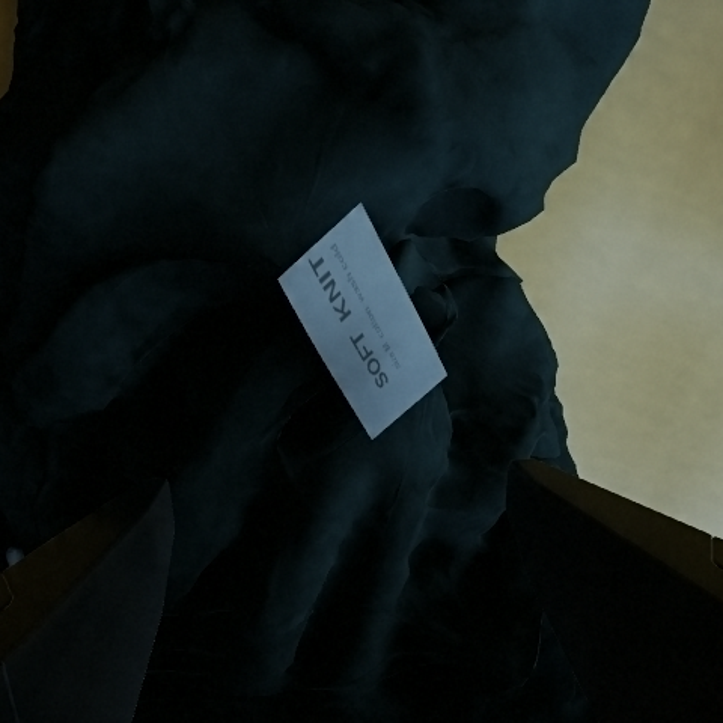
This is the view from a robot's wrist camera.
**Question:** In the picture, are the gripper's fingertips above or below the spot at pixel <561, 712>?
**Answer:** The gripper's fingertips appear above the spot at pixel <561, 712> in the picture.

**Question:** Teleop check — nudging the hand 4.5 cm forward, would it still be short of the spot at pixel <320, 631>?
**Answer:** no

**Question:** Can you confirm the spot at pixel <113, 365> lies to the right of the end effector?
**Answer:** no

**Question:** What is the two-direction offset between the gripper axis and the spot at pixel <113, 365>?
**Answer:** Go 4.5 cm left and 1.4 cm up.

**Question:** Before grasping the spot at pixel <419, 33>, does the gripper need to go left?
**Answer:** no

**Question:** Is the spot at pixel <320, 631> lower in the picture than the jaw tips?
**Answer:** Yes.

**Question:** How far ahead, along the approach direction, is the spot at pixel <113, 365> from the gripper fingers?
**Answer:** 2.9 cm in the pointing direction.

